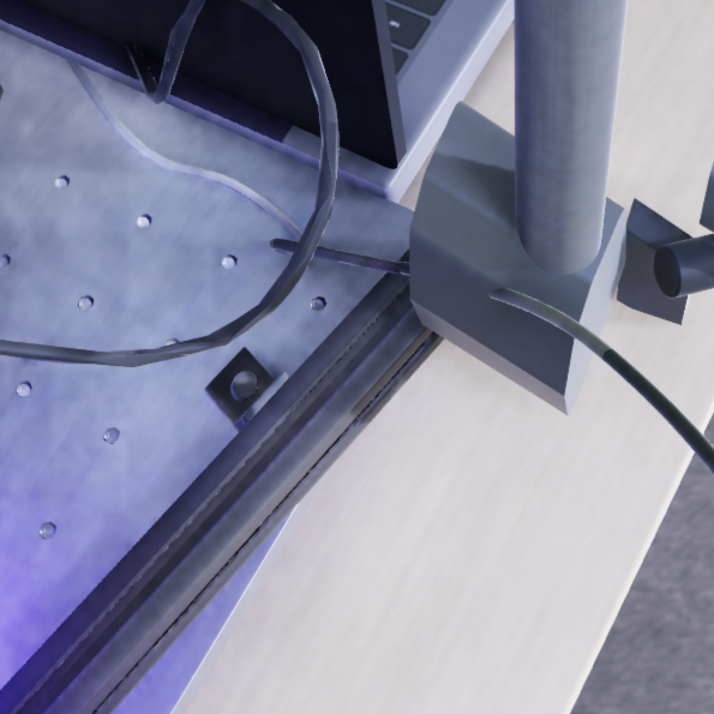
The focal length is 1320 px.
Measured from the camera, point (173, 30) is 47 centimetres away.
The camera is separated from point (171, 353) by 40 centimetres.
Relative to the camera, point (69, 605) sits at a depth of 46 centimetres.
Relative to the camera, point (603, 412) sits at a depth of 48 centimetres.
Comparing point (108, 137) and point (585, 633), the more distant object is point (108, 137).
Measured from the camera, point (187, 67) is 53 centimetres away.
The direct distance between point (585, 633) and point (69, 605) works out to 18 centimetres.
